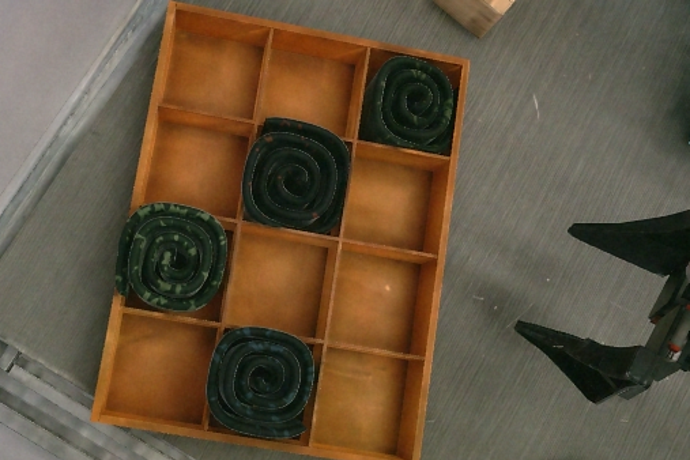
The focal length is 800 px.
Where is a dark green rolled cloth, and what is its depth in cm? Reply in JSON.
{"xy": [432, 110], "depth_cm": 67.4}
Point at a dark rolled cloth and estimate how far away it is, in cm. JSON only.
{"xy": [270, 421], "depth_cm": 61.0}
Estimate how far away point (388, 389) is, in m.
0.681
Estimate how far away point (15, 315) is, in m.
0.664
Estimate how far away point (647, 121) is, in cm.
74.5
